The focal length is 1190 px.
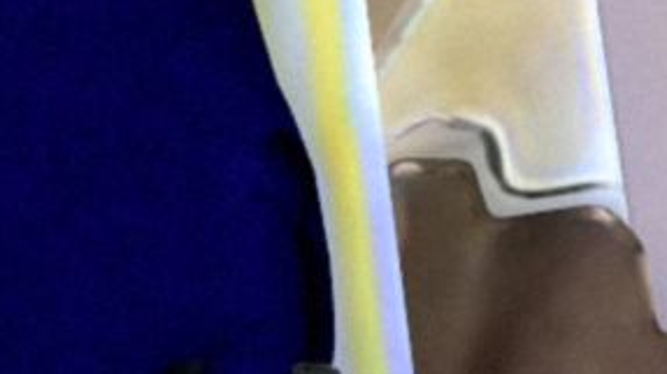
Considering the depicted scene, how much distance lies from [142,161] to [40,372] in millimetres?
22

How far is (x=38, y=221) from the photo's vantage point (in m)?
0.12

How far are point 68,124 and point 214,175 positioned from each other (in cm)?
1.5

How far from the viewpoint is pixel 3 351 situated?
11.7cm

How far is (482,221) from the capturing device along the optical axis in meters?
0.46

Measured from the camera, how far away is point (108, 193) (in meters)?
0.12

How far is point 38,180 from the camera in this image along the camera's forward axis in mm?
118

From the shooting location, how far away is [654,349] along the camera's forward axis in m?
0.47

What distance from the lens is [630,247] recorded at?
46.5cm

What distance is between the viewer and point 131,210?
0.387ft

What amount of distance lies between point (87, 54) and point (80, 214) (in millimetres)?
16

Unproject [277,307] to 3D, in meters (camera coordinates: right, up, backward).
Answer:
(-0.005, -0.012, -0.118)

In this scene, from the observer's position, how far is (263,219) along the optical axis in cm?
11.9

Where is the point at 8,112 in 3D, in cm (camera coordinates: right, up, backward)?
(-3.2, 0.7, -11.8)

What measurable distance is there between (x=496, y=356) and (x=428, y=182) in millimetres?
70

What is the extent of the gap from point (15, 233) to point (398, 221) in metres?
0.33

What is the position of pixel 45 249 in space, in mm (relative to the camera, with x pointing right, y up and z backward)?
(-28, -6, -117)

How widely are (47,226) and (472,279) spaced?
1.124 ft
